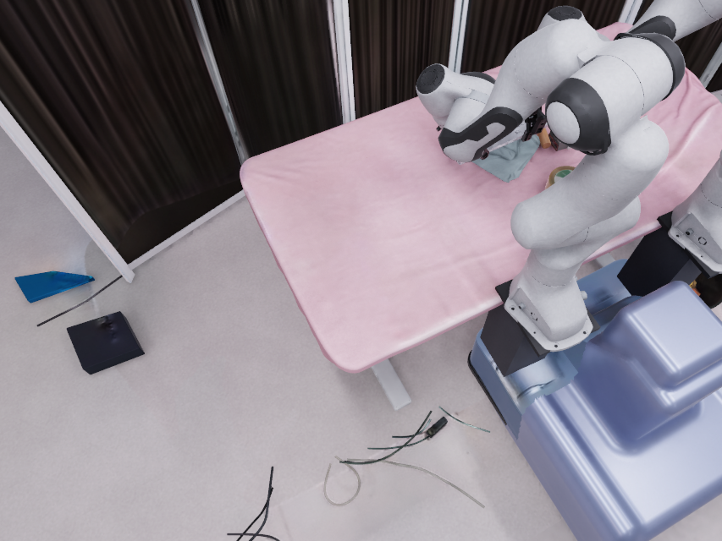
camera range gap the black case at column 93, row 343 over the surface at column 406, row 235 = 0.62 m
viewer distance to the flat blue slab at column 37, row 290 = 2.32 m
the flat blue slab at column 37, row 290–the surface at column 205, row 166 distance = 0.84 m
estimated 3D distance, the surface at column 547, row 175 to the black case at column 93, row 343 = 1.69 m
Euclidean the surface at column 406, row 235–the surface at column 311, row 213 = 0.27 m
the surface at column 295, row 166 z distance from camera = 1.67 m
the surface at column 118, row 112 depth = 1.81 m
